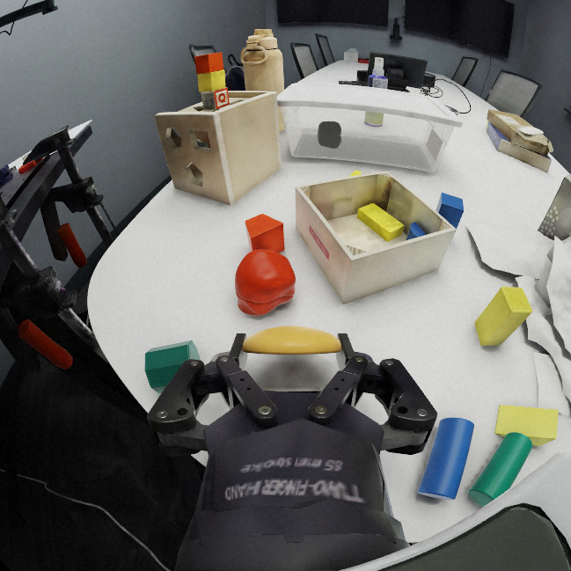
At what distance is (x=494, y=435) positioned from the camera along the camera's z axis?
0.170 meters

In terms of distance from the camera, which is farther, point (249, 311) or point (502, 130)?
point (502, 130)

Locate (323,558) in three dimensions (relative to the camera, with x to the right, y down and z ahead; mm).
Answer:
(8, 59, 39)

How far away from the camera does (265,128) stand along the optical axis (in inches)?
15.06

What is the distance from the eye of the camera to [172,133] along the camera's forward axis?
0.379 metres

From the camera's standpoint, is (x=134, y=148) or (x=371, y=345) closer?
(x=371, y=345)

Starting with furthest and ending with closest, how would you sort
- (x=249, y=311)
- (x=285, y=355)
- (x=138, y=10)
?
(x=138, y=10), (x=249, y=311), (x=285, y=355)

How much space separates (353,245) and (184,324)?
21.0cm

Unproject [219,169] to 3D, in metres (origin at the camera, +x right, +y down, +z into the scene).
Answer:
(-0.092, -0.160, 0.354)

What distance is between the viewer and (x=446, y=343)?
0.235 m

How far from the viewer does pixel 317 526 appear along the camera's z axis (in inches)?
1.90

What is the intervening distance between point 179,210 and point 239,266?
213mm

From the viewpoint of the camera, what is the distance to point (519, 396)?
0.187 metres

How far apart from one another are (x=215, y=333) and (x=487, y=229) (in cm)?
39.1

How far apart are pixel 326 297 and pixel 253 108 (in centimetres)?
28.5

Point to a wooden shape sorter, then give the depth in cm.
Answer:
(224,171), 35.4 cm

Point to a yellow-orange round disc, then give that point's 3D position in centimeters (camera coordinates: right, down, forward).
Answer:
[303, 339], at (1.1, 3.3, 17.0)

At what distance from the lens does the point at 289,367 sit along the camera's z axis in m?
0.234

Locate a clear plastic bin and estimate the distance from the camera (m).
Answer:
(375, 140), 0.426 m

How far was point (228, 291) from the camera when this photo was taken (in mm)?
292
